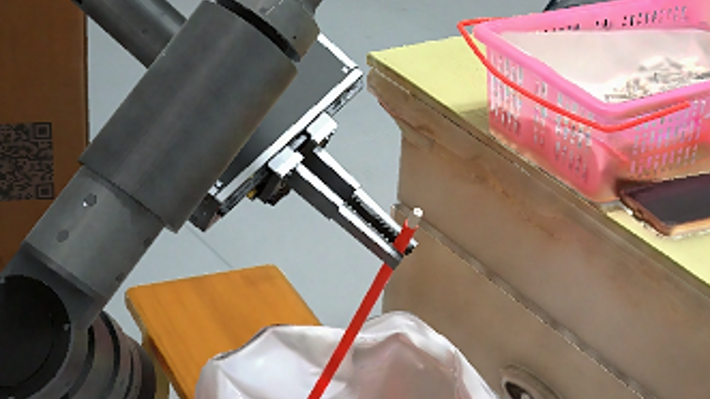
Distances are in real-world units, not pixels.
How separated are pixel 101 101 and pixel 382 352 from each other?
4.471 ft

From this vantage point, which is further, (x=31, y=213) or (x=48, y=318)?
(x=31, y=213)

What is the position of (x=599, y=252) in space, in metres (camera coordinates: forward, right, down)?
(1.423, 0.234, 0.050)

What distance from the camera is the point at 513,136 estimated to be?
4.721 ft

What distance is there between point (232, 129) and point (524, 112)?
0.64 metres

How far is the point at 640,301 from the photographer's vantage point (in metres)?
1.39

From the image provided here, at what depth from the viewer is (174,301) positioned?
164.1 centimetres

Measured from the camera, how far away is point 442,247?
5.366 ft

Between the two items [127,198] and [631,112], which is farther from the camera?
[631,112]

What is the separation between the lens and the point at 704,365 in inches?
52.35

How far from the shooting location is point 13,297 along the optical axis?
0.81 m

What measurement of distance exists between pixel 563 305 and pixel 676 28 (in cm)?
32.7

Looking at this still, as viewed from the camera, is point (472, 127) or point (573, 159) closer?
point (573, 159)

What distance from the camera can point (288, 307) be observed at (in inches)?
64.76

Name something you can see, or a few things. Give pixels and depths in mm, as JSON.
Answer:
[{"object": "red stick", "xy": [385, 273], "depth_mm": 1037}, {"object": "pink plastic basket", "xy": [528, 84], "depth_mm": 1393}]

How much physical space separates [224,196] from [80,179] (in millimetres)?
172

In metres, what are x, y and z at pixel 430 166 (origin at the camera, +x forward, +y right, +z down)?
(1.641, 0.082, -0.036)

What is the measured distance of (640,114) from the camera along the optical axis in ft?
4.28
